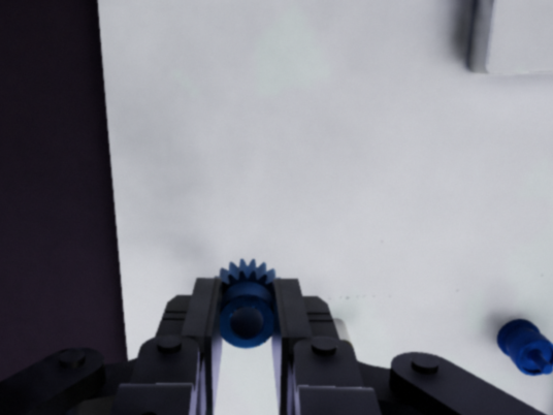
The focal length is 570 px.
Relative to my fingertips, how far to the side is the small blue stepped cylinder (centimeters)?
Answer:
right 9.0 cm
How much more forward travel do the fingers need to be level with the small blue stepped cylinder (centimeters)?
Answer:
about 3.2 cm
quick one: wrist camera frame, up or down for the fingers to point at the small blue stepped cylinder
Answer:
down
